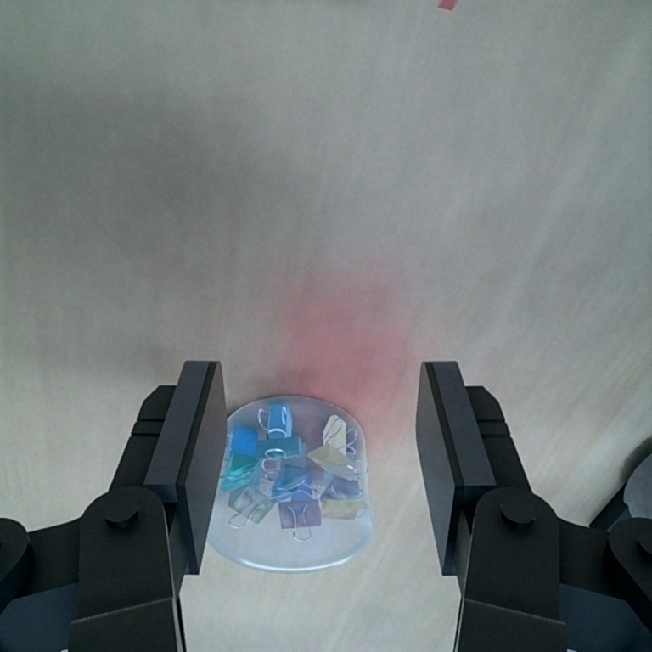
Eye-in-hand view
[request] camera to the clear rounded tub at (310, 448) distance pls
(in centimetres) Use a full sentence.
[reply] The clear rounded tub at (310, 448) sits 36.9 centimeters from the camera.
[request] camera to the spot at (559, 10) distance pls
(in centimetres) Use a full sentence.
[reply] The spot at (559, 10) sits 25.4 centimeters from the camera.
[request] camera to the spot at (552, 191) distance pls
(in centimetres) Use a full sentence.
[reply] The spot at (552, 191) sits 30.6 centimeters from the camera.
